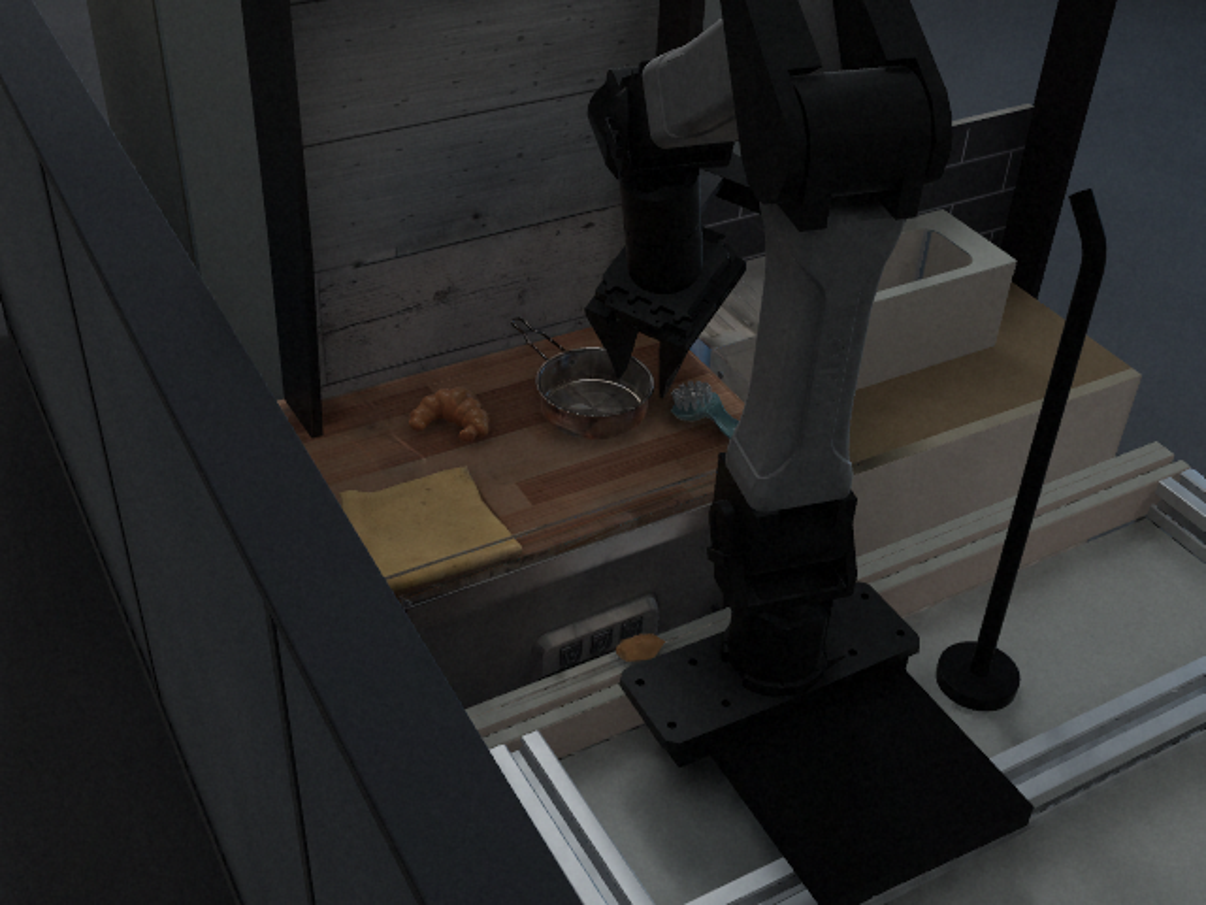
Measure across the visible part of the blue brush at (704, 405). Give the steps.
Real size ≈ 5.3 cm
Edge pixels: (670, 392), (730, 415)
Size in the image = √((730 - 670)² + (415 - 392)²) = 64 px
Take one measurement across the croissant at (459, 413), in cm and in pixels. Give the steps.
Real size ≈ 5.7 cm
Edge pixels: (420, 405), (487, 419)
Size in the image = √((487 - 420)² + (419 - 405)²) = 68 px
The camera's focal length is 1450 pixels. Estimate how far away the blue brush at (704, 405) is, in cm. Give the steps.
Depth = focal length × real size / size in the image = 1450 × 5.3 / 64 = 120.1 cm
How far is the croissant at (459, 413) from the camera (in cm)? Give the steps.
Depth = focal length × real size / size in the image = 1450 × 5.7 / 68 = 121.5 cm
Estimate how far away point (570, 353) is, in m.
1.221
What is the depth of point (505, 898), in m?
0.628
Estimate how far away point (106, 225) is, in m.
1.060
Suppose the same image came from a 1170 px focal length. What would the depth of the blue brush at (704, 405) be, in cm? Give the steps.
Depth = focal length × real size / size in the image = 1170 × 5.3 / 64 = 96.9 cm
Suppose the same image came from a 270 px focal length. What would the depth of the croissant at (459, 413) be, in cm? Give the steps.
Depth = focal length × real size / size in the image = 270 × 5.7 / 68 = 22.6 cm
